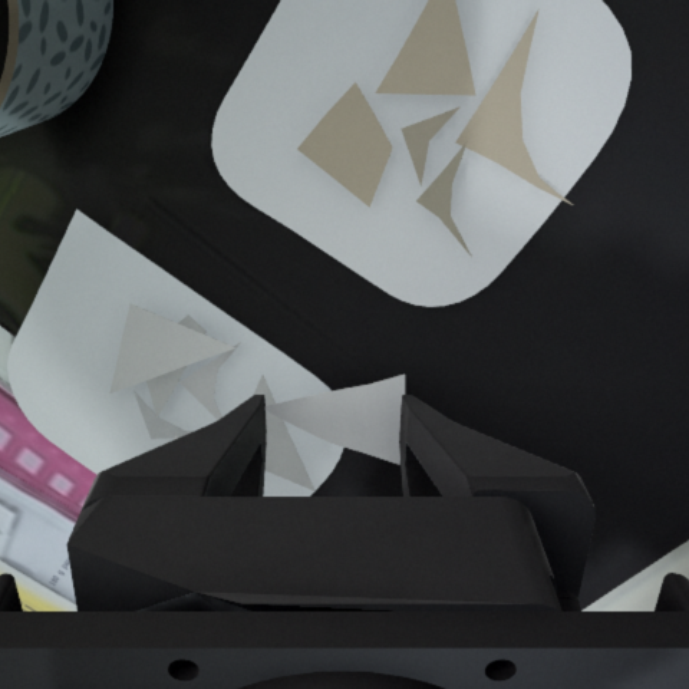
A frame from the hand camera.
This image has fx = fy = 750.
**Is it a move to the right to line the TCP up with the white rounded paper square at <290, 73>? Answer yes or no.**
no

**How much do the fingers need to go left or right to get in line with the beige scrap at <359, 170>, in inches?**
right by 0.3 inches

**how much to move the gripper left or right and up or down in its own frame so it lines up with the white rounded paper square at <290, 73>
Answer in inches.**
left by 0.4 inches, up by 3.2 inches

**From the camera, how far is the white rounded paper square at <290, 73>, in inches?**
about 7.5 inches

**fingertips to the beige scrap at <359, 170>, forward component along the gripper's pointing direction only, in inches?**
about 1.1 inches

